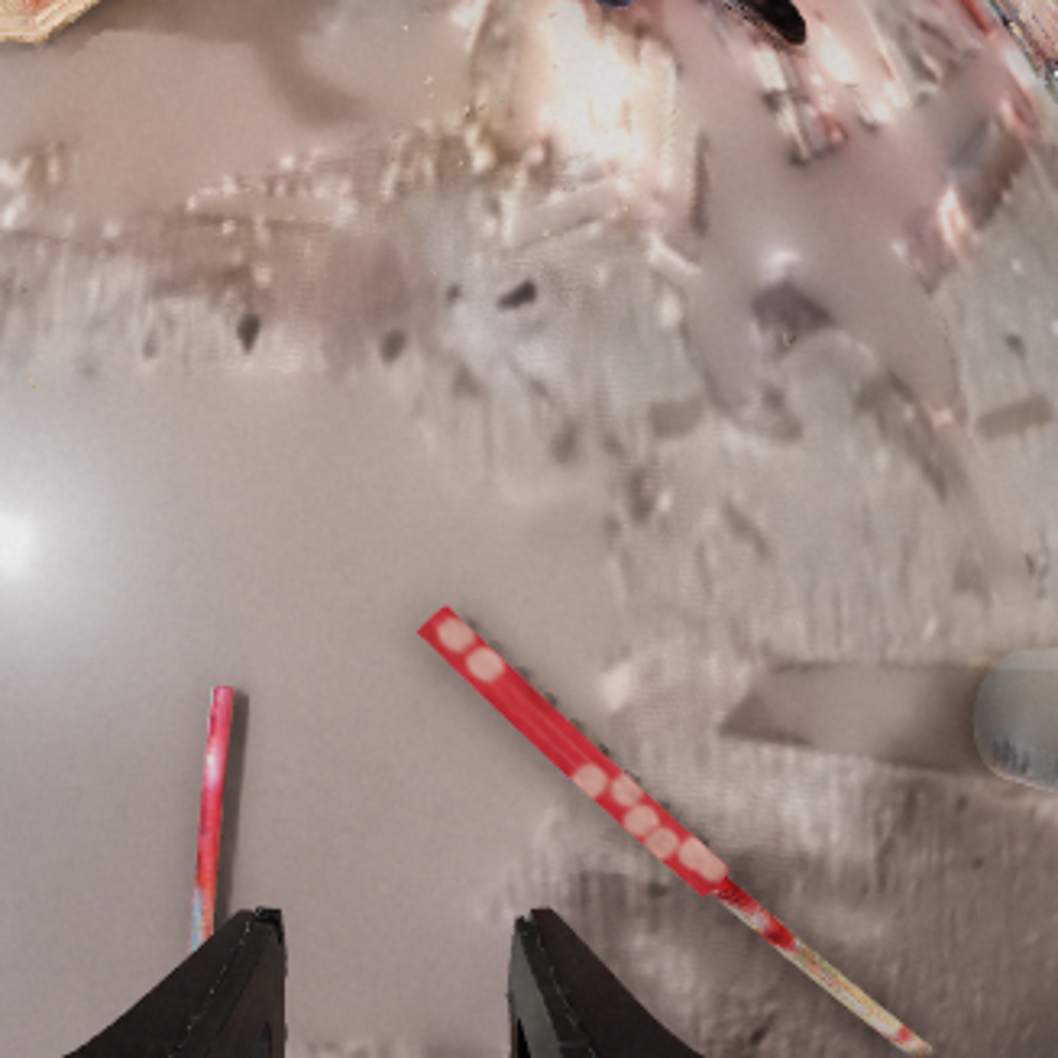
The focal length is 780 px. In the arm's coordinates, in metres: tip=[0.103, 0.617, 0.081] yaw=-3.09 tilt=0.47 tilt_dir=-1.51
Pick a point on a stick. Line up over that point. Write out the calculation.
Stick: pixel (202, 862)
Where the gripper would land: (408, 832)
Error right in the picture ≈ -0.041 m
Error up in the picture ≈ -0.008 m
Picture right, in the arm's axes = (cos(yaw), sin(yaw)) = (cos(-3.09), sin(-3.09)) = (-0.999, -0.052)
Picture up, in the arm's axes = (-sin(yaw), cos(yaw)) = (0.052, -0.999)
Move = error right * picture right + error up * picture up = -0.041 * (-0.999, -0.052) + (-0.008) * (0.052, -0.999) = (0.041, 0.010) m
Goal = tip + move = (0.103, 0.617) + (0.041, 0.010) = (0.144, 0.627) m
Length of the move = sqrt(0.041^2 + 0.010^2) = 0.042 m
Already lined up (within 0.02 m)? 0.042 >= 0.02, so no
